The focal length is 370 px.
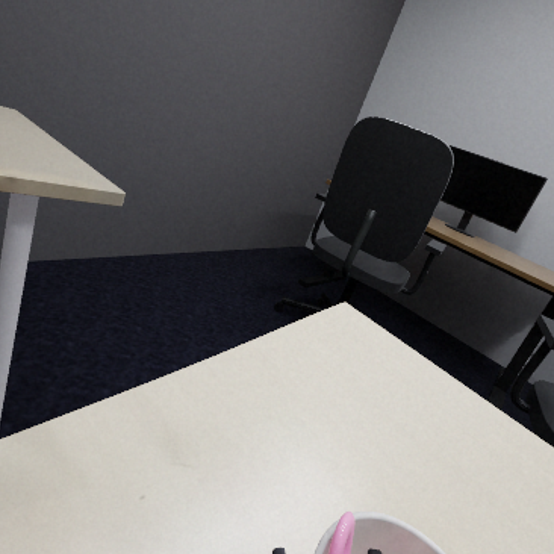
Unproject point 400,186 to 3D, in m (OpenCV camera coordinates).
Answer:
(0.513, -0.374, 1.472)

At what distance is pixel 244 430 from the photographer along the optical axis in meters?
0.296

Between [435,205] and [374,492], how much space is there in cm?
134.6

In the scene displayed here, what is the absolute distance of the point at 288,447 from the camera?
296mm

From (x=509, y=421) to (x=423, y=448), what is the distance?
0.563 ft

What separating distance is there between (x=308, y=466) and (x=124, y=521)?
12.6 centimetres

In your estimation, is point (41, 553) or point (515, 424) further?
point (515, 424)

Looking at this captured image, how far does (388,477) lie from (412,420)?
0.301ft

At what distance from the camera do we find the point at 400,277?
1.782m

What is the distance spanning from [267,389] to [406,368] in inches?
8.33

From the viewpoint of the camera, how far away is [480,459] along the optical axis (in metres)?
0.360

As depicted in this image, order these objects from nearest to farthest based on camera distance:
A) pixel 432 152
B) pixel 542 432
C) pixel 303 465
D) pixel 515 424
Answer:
pixel 303 465
pixel 515 424
pixel 542 432
pixel 432 152

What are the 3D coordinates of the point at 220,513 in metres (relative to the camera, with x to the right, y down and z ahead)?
(-0.032, 0.139, 0.235)

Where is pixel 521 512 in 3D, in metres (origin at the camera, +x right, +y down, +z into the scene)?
(0.207, 0.197, 0.317)

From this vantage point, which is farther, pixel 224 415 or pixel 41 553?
pixel 224 415

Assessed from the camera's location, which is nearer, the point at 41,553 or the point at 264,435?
the point at 41,553

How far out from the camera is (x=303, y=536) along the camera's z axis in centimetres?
23.9

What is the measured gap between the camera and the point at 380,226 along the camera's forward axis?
1572 mm

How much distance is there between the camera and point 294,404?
340mm

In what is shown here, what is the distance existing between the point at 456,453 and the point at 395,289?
1394 millimetres

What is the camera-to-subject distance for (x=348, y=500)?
272 mm

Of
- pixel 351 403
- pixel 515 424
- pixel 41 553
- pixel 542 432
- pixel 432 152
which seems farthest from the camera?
pixel 432 152

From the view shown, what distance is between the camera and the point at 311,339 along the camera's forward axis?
451 mm
